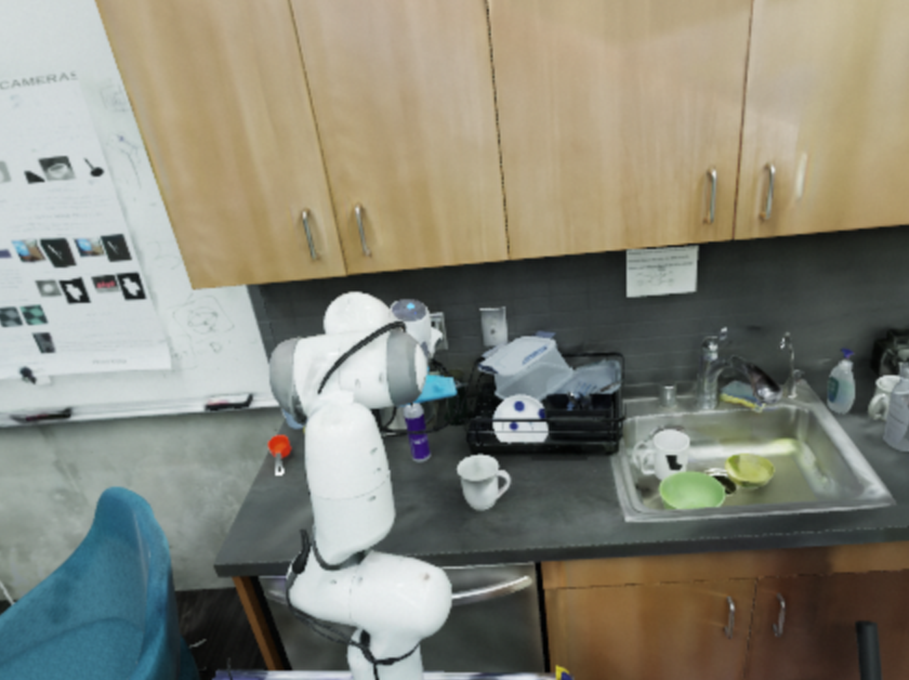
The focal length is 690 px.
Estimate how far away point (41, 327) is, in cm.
205.0
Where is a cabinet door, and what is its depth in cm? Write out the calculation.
Pixel: (424, 117)
Edges: (312, 106), (494, 89)
Size in the image = √((494 − 312)² + (106 − 89)²) = 183 px
Actual size ≈ 34.1 cm
Depth = focal length × actual size ÷ size in the image = 690 × 34.1 ÷ 183 = 128.6 cm
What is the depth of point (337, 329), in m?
1.01
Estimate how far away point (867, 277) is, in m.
1.76
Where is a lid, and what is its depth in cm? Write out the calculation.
Pixel: (521, 361)
Edges: (478, 368), (556, 343)
Size in the image = √((556 − 478)² + (368 − 343)²) = 82 px
Actual size ≈ 20.4 cm
Depth = focal length × actual size ÷ size in the image = 690 × 20.4 ÷ 82 = 171.7 cm
